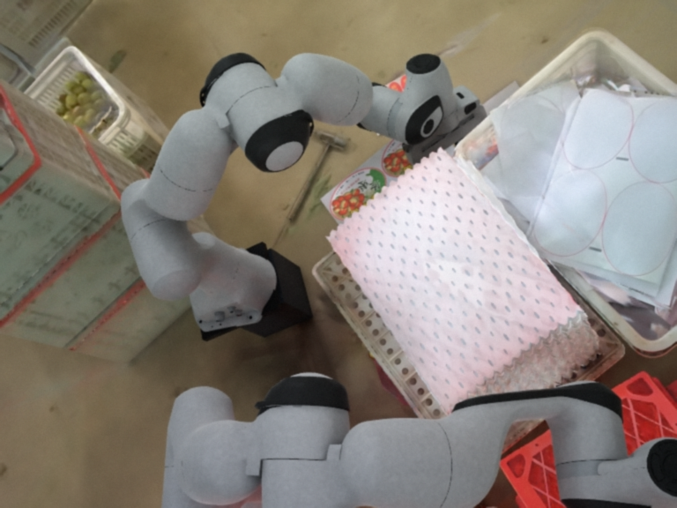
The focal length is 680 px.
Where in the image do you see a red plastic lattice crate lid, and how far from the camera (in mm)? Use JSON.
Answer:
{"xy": [545, 438], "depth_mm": 1151}

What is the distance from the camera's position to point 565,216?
1.206 metres

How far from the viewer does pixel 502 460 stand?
45.32 inches

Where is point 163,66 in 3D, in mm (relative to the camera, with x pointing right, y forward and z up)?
(-552, 2159, 591)

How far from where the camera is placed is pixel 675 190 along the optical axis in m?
1.155

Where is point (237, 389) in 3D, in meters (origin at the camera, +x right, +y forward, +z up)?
(-0.251, 1.702, -0.336)

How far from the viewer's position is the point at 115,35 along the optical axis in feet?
7.531

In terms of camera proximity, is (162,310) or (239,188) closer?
(162,310)

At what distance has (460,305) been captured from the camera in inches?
42.37

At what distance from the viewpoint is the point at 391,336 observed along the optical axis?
130.9 cm

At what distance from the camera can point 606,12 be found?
5.329 ft

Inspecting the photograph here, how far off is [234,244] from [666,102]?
1098 millimetres

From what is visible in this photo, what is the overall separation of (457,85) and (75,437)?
4.507 ft

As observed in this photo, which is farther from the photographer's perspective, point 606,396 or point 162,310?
point 162,310

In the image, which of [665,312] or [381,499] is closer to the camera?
[381,499]

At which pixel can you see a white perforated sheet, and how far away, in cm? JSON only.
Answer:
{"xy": [495, 355], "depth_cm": 103.6}

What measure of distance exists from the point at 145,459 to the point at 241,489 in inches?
39.55

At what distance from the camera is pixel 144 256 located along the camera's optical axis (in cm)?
122.2

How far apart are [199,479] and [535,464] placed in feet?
1.971
